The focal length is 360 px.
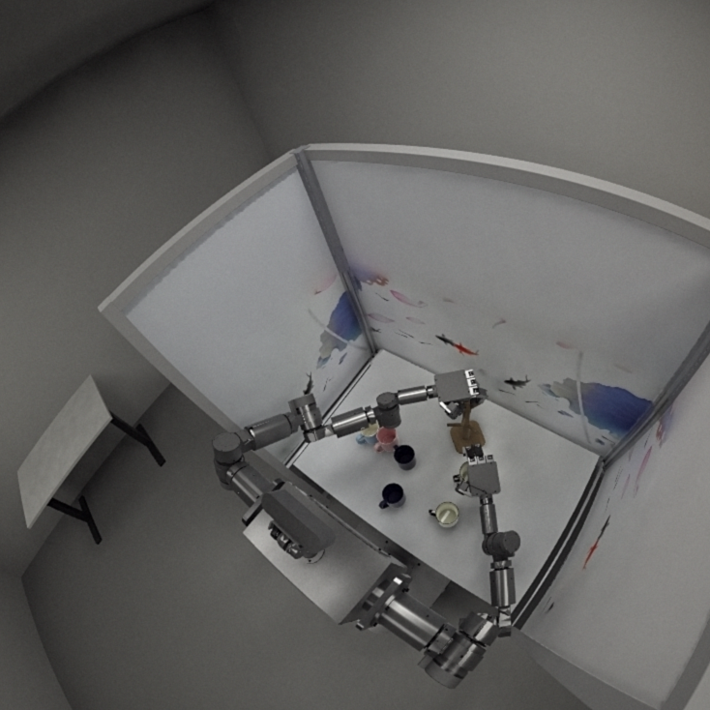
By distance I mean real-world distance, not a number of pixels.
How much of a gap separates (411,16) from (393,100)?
1.899 feet

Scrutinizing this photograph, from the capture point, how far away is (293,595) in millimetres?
1792

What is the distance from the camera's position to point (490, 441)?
4.425 feet

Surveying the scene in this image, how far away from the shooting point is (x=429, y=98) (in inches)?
65.26

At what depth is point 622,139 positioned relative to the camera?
3.730ft

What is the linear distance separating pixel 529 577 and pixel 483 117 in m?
2.14

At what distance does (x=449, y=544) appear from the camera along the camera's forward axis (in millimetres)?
1155

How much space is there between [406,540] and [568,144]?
1.95 metres

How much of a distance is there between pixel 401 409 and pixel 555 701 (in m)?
1.85

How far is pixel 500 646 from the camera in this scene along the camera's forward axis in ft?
4.38

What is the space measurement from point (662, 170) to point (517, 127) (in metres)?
0.78

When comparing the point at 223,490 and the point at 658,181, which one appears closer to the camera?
the point at 658,181

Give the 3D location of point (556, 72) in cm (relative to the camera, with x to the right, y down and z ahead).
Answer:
(92.5, -129.8, 110.4)

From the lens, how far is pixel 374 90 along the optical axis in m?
1.82

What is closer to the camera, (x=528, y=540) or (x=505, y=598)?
(x=505, y=598)

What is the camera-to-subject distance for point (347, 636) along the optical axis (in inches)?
62.13

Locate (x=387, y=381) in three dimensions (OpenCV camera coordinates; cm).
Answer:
(15.0, 12.3, 165.7)

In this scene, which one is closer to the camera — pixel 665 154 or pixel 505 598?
pixel 505 598

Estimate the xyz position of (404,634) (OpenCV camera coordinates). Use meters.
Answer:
(0.103, 0.573, 0.580)

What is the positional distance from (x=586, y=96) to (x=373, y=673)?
307.2 cm

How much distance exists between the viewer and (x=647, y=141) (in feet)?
3.44

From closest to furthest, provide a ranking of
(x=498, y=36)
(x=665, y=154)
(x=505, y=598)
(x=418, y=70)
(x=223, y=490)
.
(x=505, y=598) < (x=665, y=154) < (x=498, y=36) < (x=418, y=70) < (x=223, y=490)

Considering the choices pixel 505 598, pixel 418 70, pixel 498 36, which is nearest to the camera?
pixel 505 598
